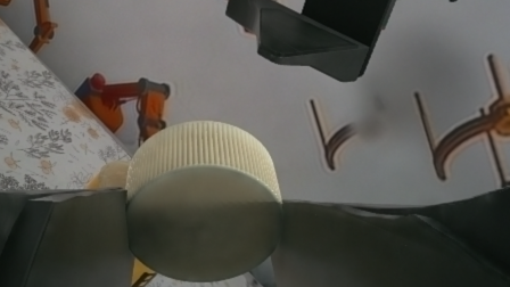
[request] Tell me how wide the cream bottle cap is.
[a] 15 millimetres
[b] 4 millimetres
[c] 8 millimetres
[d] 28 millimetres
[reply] d
